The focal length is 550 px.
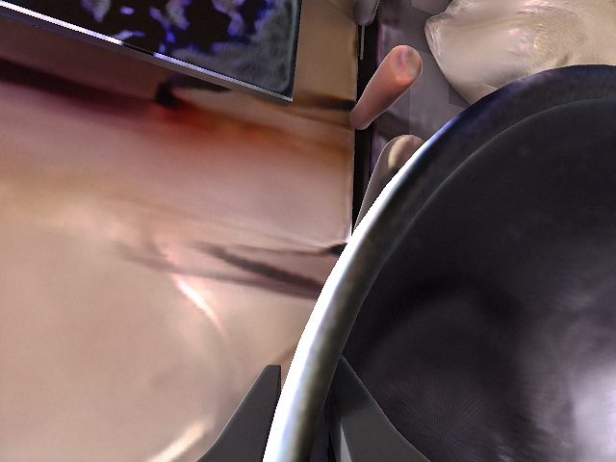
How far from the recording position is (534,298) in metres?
0.183

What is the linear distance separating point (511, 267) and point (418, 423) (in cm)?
5.8

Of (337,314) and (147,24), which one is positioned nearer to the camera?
(337,314)

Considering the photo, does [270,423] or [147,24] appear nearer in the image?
[270,423]

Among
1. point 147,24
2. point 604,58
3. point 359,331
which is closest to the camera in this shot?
point 359,331

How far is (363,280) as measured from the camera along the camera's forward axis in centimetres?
8.1

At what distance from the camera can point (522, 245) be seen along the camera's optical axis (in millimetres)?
171

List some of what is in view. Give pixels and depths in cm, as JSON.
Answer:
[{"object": "reddish-pink handled knife", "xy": [404, 57], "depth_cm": 26.3}]

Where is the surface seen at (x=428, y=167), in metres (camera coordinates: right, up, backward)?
(0.020, 0.010, -0.089)

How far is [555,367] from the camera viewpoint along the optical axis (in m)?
0.190

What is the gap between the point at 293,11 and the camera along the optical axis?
0.909 feet

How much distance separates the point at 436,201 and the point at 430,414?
0.076 metres

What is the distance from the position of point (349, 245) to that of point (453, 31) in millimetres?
346

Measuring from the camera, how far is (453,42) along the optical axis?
1.240ft

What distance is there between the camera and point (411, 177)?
0.087 metres

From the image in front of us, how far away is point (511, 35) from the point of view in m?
0.353

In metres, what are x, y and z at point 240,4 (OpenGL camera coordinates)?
(-0.033, 0.109, -0.264)

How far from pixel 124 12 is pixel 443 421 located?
20.8 cm
